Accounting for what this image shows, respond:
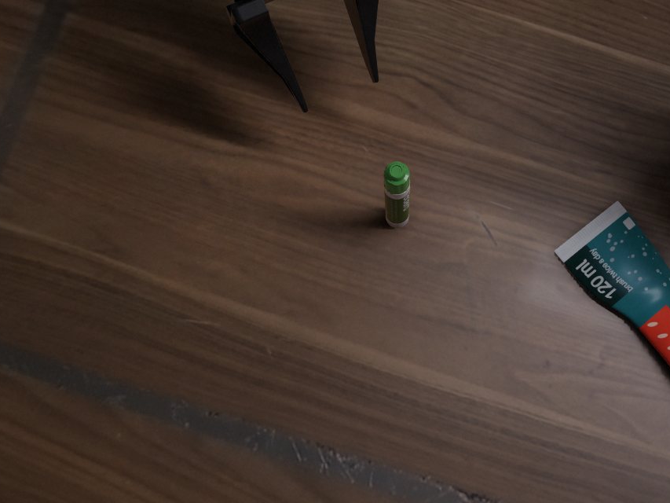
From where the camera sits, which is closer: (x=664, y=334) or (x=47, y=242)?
(x=664, y=334)

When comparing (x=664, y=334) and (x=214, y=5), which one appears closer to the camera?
(x=664, y=334)

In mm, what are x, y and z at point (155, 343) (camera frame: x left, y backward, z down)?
(132, -901, 68)

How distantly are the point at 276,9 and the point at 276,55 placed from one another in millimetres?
162

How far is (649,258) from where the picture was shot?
88.5 centimetres

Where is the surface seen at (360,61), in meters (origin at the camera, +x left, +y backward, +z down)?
(-0.019, -0.942, -0.146)

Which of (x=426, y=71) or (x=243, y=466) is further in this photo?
(x=426, y=71)

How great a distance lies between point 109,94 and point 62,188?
8.2 cm

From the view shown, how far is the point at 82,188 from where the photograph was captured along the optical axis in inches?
36.65

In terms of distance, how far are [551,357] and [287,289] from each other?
0.654ft

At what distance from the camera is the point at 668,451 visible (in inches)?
34.00

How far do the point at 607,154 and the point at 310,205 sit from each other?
22.6 centimetres

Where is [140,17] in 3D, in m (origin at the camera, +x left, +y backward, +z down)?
(0.153, -0.960, -0.183)

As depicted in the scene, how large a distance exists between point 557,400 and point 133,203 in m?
0.347

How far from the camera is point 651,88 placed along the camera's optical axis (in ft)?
3.034

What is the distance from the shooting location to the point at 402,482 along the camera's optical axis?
0.869 meters

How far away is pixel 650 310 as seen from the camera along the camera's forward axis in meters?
0.874

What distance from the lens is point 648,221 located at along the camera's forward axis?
2.959ft

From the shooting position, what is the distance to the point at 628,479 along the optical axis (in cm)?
86.1

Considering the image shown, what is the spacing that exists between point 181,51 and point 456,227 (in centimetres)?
25.5

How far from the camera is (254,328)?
90.0 cm
